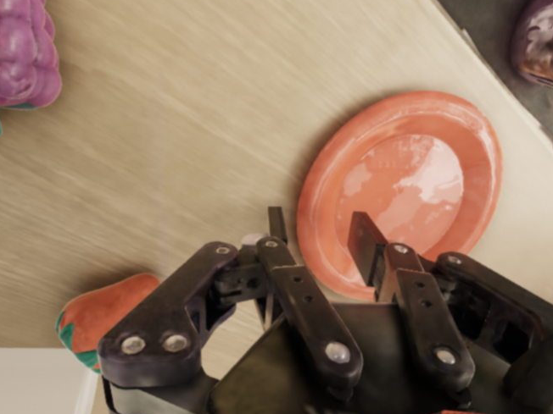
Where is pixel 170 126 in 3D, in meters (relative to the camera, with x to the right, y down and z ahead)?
(-0.051, -0.039, 0.157)

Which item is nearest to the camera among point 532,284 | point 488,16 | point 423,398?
point 423,398

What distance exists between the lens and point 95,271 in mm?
176

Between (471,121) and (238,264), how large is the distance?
0.15m

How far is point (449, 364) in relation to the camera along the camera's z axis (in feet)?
0.24

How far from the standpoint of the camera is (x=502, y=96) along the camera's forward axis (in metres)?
0.19

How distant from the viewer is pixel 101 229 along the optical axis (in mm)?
168

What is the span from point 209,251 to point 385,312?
0.06m

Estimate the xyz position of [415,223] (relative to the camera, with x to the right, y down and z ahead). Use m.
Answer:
(0.088, 0.011, 0.211)

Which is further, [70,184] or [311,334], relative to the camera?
[70,184]

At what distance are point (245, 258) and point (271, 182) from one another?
66mm

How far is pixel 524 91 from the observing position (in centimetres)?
39.5

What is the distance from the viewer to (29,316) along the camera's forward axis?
17.7 centimetres

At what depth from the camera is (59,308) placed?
179mm

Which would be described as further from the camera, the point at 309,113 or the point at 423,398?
the point at 309,113

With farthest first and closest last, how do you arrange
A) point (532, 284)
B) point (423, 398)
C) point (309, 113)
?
point (532, 284) → point (309, 113) → point (423, 398)

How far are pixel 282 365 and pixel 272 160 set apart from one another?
117mm

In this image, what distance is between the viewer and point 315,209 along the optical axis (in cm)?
18.1

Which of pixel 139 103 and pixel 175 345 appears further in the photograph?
pixel 139 103

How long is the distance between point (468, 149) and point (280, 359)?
0.576 feet

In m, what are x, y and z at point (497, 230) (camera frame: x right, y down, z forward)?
(0.157, 0.017, 0.236)

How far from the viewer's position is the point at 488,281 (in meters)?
0.11

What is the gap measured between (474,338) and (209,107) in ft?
0.48
